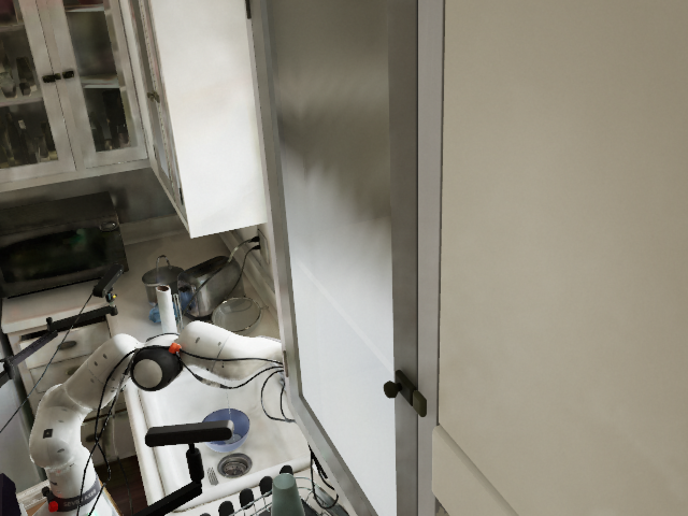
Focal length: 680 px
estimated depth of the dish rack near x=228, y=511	1.67 meters
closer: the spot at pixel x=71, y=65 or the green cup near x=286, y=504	The green cup near x=286, y=504
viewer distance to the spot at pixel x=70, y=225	2.90 meters
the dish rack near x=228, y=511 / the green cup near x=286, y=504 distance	0.15 meters
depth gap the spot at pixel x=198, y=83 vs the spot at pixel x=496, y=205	1.55 meters
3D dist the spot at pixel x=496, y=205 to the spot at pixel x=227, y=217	1.85 meters
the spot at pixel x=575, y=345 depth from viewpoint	0.50 meters
